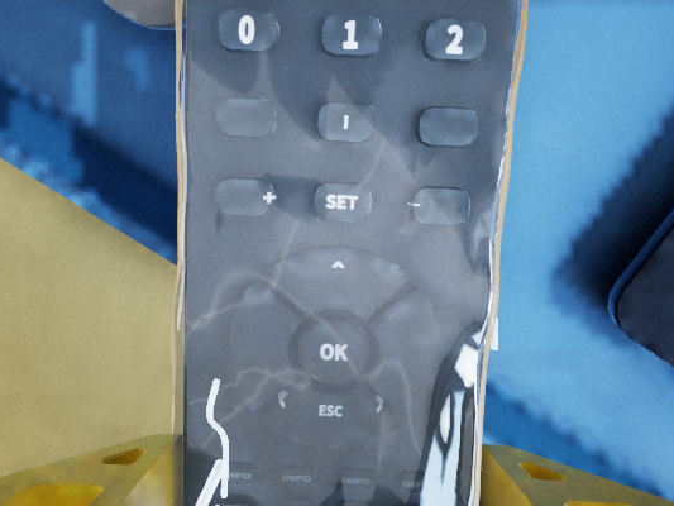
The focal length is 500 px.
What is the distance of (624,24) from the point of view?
0.418 ft

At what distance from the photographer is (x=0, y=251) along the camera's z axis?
0.480ft

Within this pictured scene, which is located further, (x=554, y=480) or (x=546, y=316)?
(x=546, y=316)

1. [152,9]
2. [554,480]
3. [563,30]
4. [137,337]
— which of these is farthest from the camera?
[137,337]

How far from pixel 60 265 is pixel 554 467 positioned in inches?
5.48

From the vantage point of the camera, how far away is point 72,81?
13.2 cm

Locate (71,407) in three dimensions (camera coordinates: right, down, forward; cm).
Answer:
(-8.6, 5.0, 15.7)

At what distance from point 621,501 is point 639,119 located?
10.1 cm

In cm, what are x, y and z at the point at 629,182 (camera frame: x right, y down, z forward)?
(7.8, -1.9, 13.6)

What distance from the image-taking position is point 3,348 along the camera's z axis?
0.503 feet

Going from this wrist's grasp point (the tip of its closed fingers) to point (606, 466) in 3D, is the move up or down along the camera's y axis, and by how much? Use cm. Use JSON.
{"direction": "down", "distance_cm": 2.5}

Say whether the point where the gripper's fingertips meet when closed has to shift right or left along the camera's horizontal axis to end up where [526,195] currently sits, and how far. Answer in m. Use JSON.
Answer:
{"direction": "right", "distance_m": 0.053}

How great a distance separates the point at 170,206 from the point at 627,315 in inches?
4.79

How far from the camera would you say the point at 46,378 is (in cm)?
15.5

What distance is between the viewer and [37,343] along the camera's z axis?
0.153 metres

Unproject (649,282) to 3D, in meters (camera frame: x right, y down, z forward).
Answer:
(0.077, 0.007, 0.126)

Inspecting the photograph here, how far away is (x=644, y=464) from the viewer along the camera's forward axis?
15.4 cm

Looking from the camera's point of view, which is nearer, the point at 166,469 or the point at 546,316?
the point at 166,469

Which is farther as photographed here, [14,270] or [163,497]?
[14,270]

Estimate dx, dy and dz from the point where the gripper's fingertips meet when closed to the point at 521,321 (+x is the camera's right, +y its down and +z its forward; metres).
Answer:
(0.055, -0.019, 0.052)

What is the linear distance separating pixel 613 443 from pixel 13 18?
0.209 metres

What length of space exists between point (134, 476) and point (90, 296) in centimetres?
9.1

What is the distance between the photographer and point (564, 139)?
134 millimetres

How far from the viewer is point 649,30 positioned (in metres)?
0.128

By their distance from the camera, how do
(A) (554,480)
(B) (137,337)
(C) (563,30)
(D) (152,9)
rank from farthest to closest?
(B) (137,337), (C) (563,30), (D) (152,9), (A) (554,480)

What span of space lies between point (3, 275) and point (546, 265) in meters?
0.161

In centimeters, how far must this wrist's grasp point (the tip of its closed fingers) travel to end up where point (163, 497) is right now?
2.9
